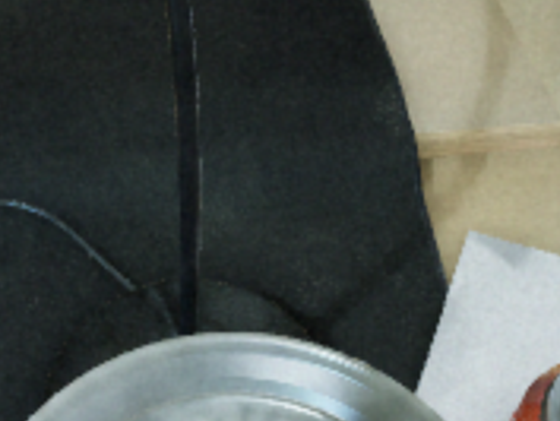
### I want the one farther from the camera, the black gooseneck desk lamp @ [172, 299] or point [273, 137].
Point [273, 137]

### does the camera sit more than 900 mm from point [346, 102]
Nope

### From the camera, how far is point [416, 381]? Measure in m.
0.407 m

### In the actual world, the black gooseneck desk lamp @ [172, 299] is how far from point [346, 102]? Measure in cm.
15.6 cm

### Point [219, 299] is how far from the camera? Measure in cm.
40.1 cm

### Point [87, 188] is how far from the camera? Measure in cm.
44.6 cm

